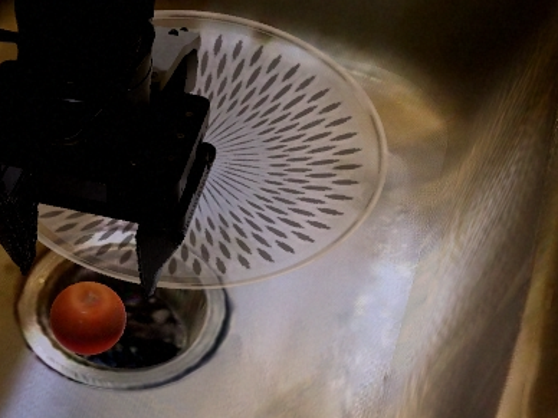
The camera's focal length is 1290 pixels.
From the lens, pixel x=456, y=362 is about 0.564 meters away.
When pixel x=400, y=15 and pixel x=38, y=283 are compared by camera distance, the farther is pixel x=400, y=15.
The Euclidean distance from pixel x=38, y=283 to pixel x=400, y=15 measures 0.300 meters.
